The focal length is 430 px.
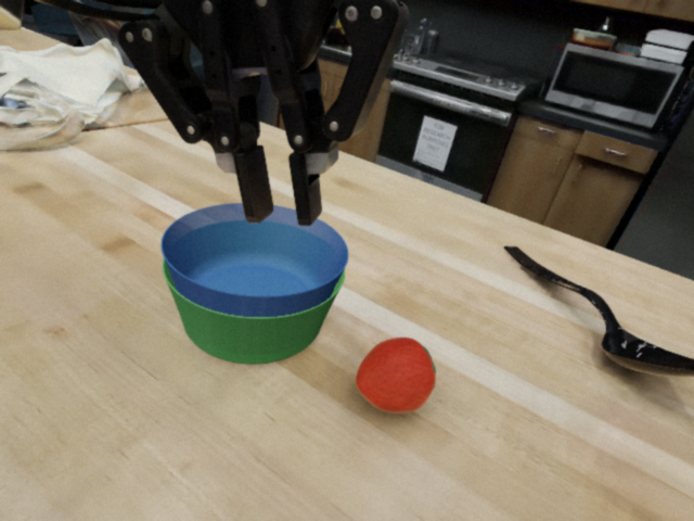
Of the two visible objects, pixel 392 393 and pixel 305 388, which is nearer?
pixel 392 393

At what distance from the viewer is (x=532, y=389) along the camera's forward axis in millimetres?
301

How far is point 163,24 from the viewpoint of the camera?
0.660ft

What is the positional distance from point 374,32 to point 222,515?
8.67 inches

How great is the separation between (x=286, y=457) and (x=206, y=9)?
8.51 inches

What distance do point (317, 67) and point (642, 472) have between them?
29.4 cm

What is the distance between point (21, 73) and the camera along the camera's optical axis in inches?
21.96

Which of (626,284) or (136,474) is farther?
(626,284)

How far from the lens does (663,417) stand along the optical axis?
0.298 m

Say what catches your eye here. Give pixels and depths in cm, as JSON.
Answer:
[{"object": "white cloth bag", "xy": [89, 86], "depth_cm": 61.2}, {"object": "green bowl", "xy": [267, 348], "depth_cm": 26.7}, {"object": "red strawberry", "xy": [382, 384], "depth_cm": 23.9}, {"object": "black serving spoon", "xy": [634, 353], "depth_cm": 34.8}]

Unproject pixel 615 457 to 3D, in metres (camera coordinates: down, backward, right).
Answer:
(0.120, -0.263, 0.163)

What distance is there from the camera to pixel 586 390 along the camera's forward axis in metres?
0.309

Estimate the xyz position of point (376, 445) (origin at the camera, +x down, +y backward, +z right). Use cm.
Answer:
(10.4, -24.3, 1.7)

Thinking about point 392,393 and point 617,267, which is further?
point 617,267

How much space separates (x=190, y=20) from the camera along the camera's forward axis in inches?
7.56

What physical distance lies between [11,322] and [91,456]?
12.4cm

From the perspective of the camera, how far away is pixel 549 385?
0.306m

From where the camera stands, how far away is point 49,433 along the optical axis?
21.9cm
